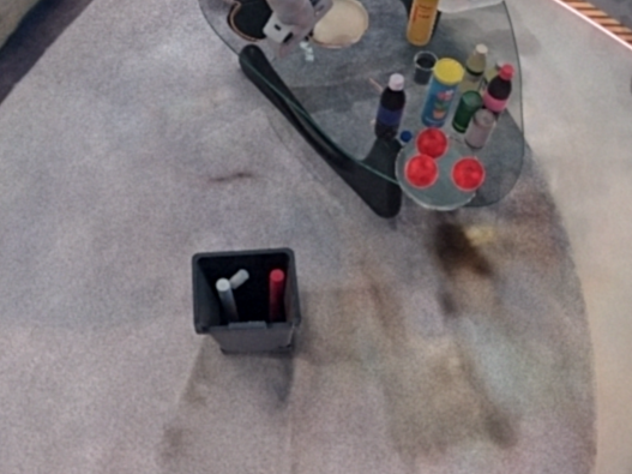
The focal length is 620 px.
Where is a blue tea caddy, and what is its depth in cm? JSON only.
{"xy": [445, 96], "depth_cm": 142.4}
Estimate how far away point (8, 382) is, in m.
1.491
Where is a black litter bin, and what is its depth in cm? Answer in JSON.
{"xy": [264, 309], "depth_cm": 164.3}
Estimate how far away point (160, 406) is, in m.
1.512
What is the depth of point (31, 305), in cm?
161.0
